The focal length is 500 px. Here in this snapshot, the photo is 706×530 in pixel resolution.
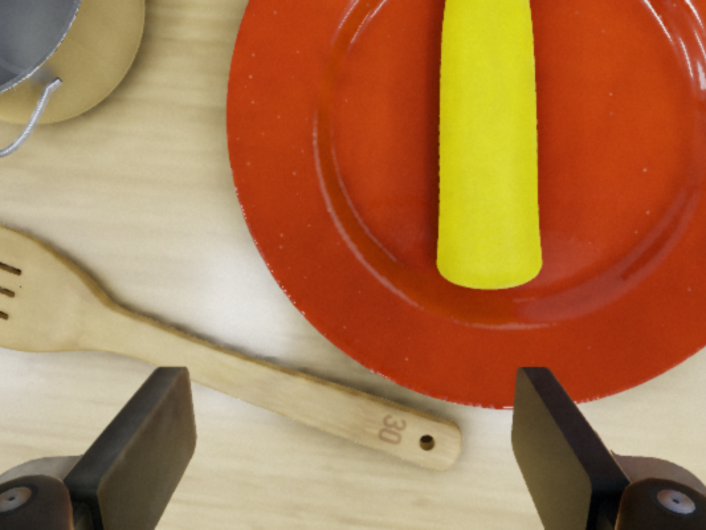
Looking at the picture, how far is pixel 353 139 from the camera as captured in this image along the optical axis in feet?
0.787

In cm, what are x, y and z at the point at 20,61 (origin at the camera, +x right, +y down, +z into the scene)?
(-16.5, -10.1, 25.3)

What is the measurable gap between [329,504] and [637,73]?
257mm

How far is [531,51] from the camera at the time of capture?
0.203 metres

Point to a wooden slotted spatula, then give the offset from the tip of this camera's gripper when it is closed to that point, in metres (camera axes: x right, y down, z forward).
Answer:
(44, 309), offset (-0.153, -0.008, 0.134)

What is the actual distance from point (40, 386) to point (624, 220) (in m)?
0.304

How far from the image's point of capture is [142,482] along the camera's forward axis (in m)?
0.087

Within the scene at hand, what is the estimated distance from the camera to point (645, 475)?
0.076 meters

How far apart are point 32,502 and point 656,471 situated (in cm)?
8.9

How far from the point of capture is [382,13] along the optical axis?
235 mm

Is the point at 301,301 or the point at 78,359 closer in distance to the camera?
the point at 301,301

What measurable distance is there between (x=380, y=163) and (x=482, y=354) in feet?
0.333

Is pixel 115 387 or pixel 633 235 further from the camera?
pixel 115 387

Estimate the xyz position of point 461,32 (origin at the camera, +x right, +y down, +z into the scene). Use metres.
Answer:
(0.044, -0.095, 0.202)

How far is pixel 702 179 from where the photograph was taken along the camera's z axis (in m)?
0.221

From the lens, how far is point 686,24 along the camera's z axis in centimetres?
21.9

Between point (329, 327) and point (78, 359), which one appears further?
point (78, 359)

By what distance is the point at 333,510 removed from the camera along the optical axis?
0.255 meters
